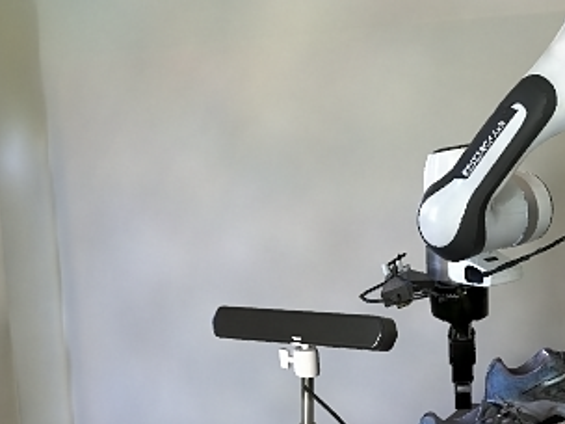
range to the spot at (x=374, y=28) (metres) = 2.1
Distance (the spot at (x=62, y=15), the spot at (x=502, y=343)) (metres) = 1.1
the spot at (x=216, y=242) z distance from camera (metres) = 2.3
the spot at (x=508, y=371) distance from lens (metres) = 1.9
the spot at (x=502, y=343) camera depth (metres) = 2.0
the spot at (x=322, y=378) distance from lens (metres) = 2.2
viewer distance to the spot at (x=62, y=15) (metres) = 2.4
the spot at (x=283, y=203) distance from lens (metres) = 2.2
